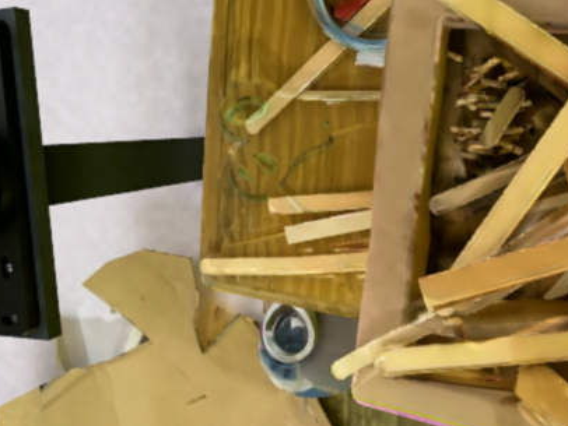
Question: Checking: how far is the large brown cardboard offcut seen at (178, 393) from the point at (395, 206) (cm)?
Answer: 54.1 centimetres

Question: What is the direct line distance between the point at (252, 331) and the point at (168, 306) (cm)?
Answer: 9.1 centimetres

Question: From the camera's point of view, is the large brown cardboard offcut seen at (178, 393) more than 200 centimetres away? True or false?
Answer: False

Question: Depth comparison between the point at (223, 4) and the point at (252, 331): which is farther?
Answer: The point at (252, 331)

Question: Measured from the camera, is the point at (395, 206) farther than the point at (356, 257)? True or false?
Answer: False

